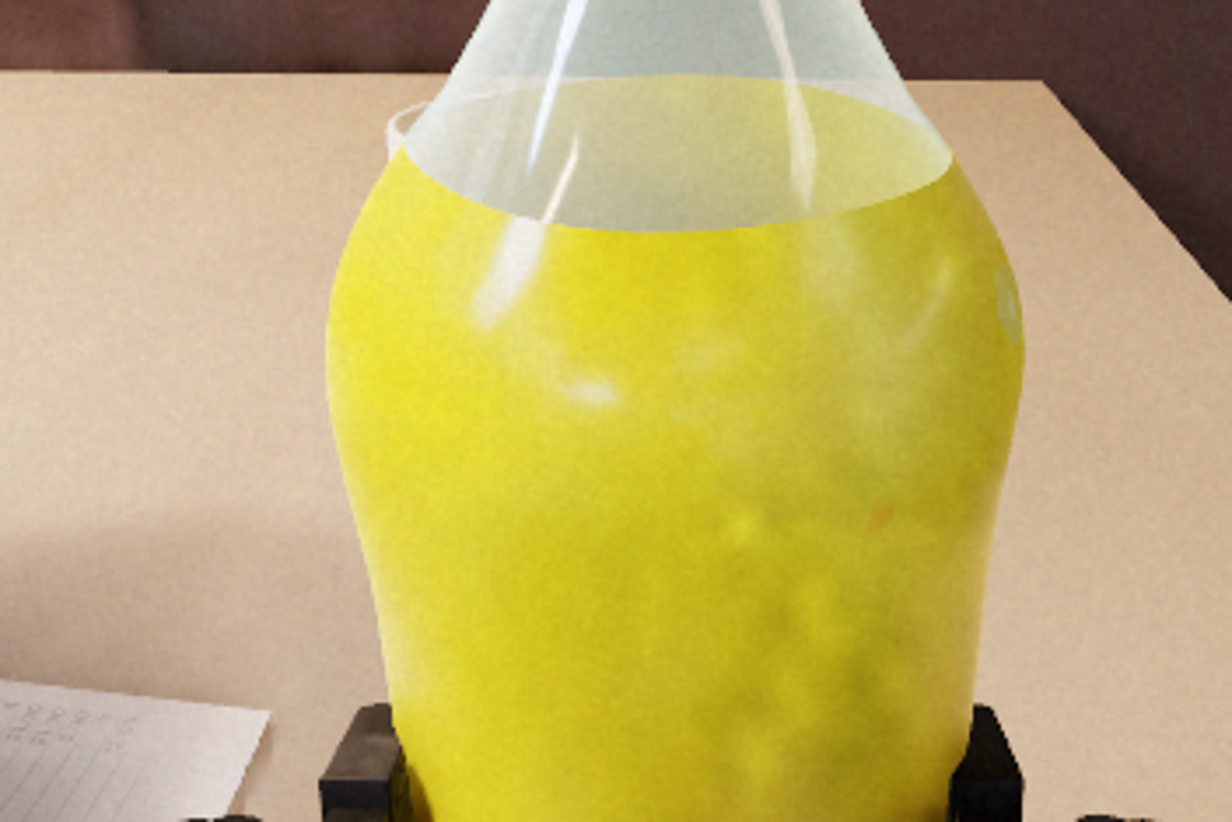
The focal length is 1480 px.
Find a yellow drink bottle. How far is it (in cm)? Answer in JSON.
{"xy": [586, 267], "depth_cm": 11.7}
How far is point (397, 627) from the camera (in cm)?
14.4
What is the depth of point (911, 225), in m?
0.126
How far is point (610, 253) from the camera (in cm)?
11.7
